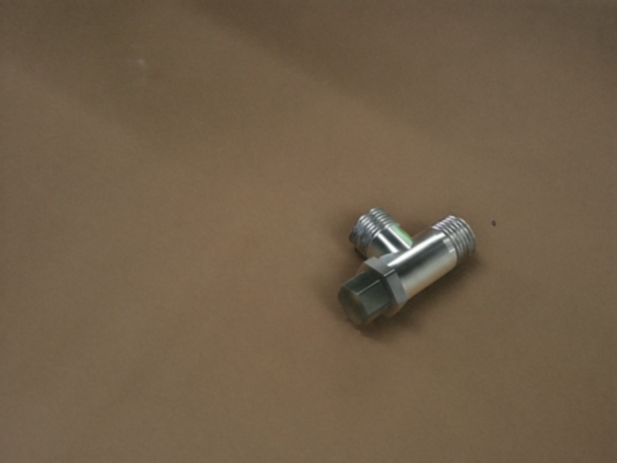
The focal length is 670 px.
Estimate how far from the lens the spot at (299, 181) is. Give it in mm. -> approximately 292 mm
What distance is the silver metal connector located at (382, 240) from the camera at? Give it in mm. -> approximately 258 mm
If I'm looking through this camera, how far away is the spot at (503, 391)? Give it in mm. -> approximately 250 mm
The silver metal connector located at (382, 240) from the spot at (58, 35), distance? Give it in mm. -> approximately 191 mm
